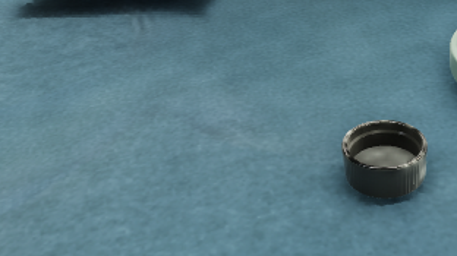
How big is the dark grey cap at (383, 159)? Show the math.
Real size ≈ 2.5 cm
Edge pixels: (342, 159), (426, 159)
Apparent size = 426 - 342 = 84 px
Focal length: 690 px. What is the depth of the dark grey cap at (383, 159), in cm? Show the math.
Depth = focal length × real size / apparent size = 690 × 2.5 / 84 = 20.5 cm
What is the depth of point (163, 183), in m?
0.220
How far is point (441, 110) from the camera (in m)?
0.246
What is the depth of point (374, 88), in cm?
26.3
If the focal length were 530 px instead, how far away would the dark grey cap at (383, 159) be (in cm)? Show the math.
Depth = focal length × real size / apparent size = 530 × 2.5 / 84 = 15.8 cm
